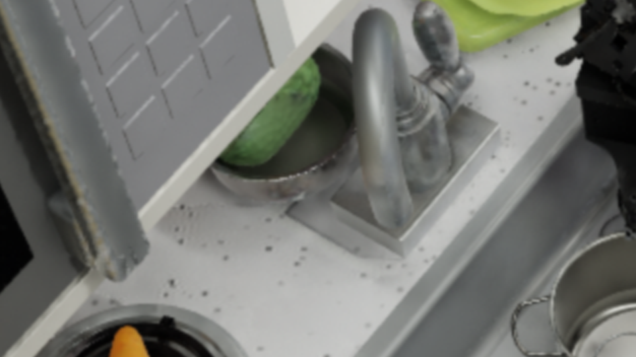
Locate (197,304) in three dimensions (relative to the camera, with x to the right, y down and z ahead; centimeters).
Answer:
(-6.3, 6.6, 120.3)

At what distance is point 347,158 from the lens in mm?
1227

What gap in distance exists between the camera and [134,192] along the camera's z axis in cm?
87.5

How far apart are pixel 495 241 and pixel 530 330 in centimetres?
6.5

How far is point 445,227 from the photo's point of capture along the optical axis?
120.6cm

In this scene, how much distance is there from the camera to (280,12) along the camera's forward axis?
2.946 feet

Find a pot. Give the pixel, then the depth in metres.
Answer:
[607,288], 1.227 metres

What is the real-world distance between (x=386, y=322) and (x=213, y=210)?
124mm

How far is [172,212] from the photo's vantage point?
4.070 feet

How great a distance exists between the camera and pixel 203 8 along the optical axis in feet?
2.799

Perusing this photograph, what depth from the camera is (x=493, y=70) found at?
4.138 ft

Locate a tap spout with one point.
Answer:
[381, 36]

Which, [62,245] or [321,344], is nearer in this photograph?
[62,245]

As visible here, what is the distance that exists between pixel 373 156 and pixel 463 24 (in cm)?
24.3

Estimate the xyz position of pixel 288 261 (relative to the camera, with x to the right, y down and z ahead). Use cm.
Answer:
(-1.6, 4.4, 121.0)

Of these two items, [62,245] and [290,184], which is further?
[290,184]

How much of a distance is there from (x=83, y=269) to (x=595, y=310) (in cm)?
43.7

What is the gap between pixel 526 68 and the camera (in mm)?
1258
